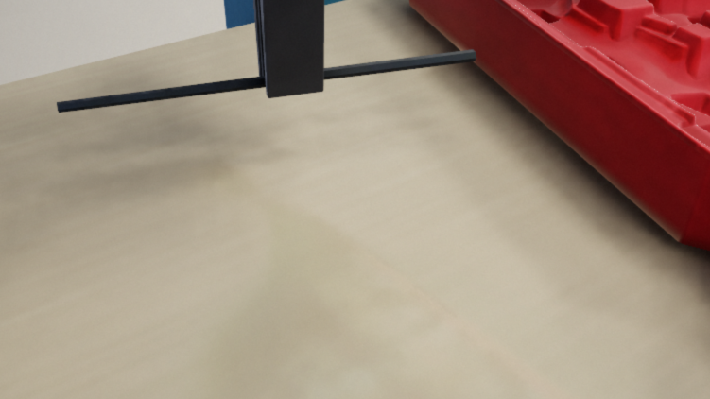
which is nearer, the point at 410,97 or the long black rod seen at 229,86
the long black rod seen at 229,86
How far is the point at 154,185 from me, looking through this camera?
31.3 centimetres
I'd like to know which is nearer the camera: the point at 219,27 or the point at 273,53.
the point at 273,53
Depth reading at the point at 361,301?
26.0 centimetres
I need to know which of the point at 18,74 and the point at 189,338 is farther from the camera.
the point at 18,74
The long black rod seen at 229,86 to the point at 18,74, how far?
187.6 centimetres
